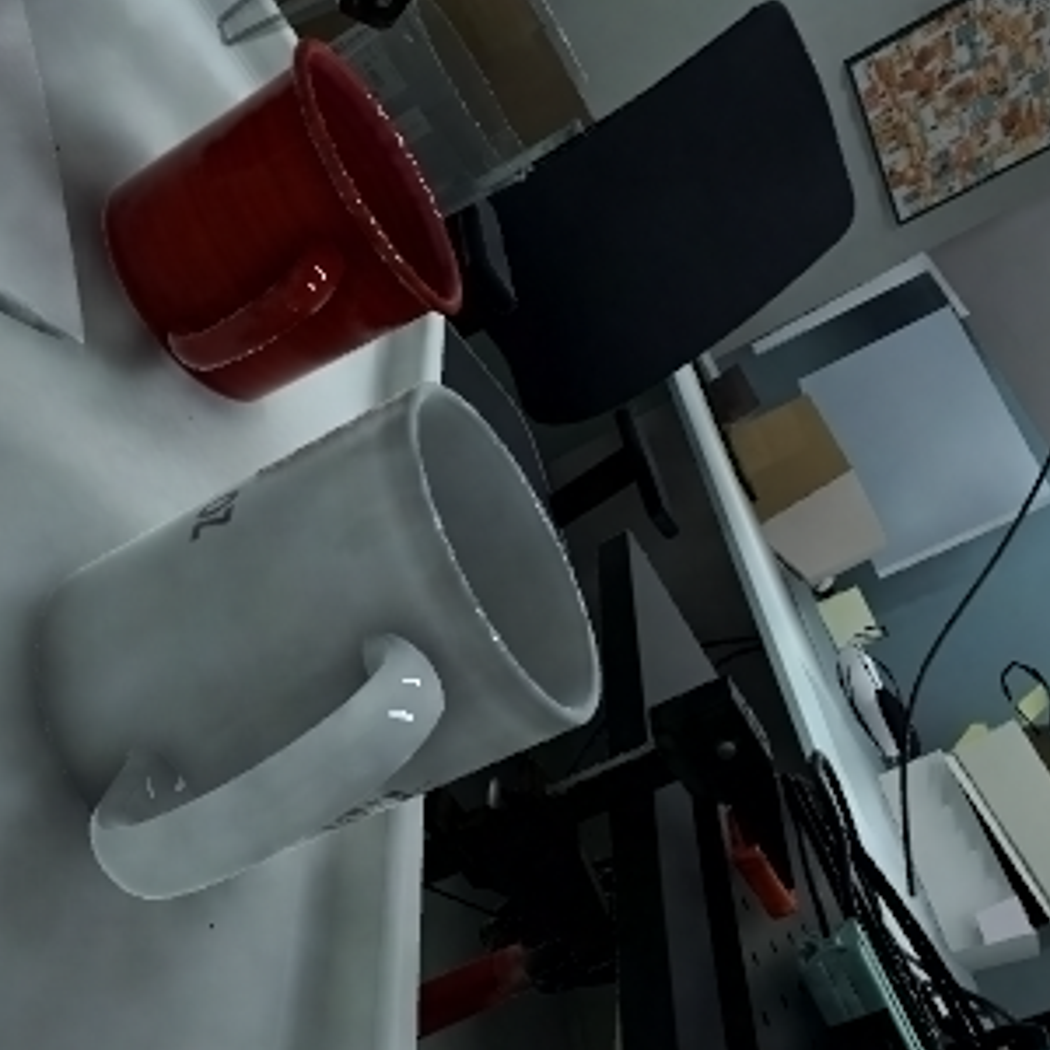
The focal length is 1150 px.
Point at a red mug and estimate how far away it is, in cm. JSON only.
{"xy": [327, 222], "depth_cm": 32.7}
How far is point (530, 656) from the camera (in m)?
0.282
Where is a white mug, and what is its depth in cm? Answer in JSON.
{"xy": [229, 722], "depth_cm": 22.7}
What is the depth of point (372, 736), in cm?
19.4
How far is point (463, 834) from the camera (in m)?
0.422
